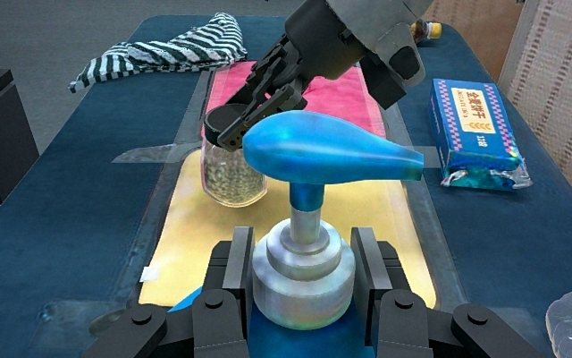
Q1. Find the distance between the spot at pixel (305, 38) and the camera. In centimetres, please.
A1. about 41.7 cm

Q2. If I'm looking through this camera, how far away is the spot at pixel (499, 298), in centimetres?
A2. about 47.0 cm

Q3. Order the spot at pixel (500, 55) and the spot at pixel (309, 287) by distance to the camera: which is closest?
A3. the spot at pixel (309, 287)

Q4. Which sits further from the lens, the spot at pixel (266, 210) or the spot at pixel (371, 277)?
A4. the spot at pixel (266, 210)

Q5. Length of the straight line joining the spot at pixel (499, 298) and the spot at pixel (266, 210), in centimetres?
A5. about 26.5 cm

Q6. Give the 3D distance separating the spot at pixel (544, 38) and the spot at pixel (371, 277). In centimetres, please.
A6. about 95.5 cm

